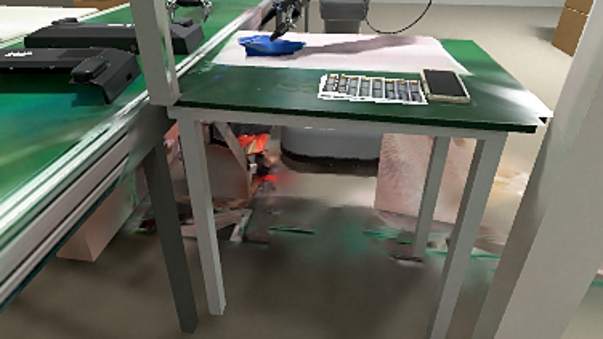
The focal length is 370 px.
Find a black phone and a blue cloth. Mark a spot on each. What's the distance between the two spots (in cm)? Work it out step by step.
Black phone: pixel (453, 90), depth ≈ 79.3 cm
Blue cloth: pixel (255, 49), depth ≈ 98.7 cm
Gap across the image ≈ 46.5 cm
Depth gap = 98.7 − 79.3 = 19.4 cm
Total distance = √(gap across the image² + depth gap²) = √(46.5² + 19.4²) = 50.4 cm
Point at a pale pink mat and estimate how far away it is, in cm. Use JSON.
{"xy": [353, 53], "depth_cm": 102.2}
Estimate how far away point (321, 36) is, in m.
1.187
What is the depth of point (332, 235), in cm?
147.9
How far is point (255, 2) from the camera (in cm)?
185.6
